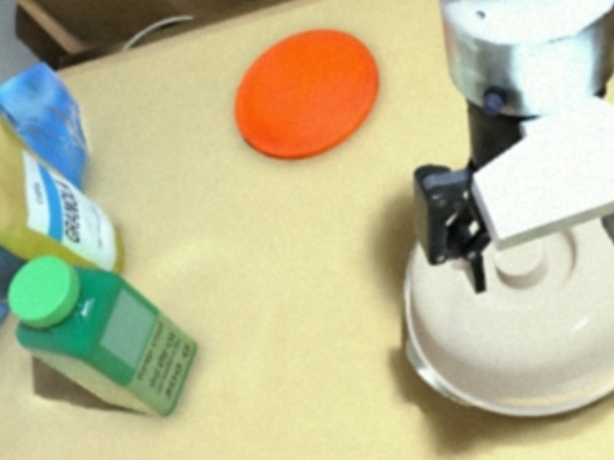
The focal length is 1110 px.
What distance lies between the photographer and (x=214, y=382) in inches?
40.35

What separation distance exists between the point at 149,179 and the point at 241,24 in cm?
20.9

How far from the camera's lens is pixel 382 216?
3.434 ft

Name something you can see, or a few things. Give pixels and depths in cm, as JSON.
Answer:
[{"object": "green bottle", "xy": [95, 355], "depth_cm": 90.8}, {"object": "granola pouch", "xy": [27, 226], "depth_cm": 100.0}, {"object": "orange round lid", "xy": [285, 122], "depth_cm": 113.4}]

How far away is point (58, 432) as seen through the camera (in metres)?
1.061

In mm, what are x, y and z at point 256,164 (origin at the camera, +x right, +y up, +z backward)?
(-51, 67, -1132)

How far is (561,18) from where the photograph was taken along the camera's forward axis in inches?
19.72

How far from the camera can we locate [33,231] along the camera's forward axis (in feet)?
3.294

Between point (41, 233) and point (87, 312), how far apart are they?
13.8 centimetres

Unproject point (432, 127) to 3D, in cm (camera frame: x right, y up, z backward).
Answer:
(12.2, 9.9, -107.5)

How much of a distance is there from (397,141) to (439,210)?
0.470 metres

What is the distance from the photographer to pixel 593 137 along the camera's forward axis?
0.521 m

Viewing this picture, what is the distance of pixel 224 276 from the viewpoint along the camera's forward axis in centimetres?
107.9

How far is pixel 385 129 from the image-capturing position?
109.4 centimetres

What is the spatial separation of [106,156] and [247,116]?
0.171 meters
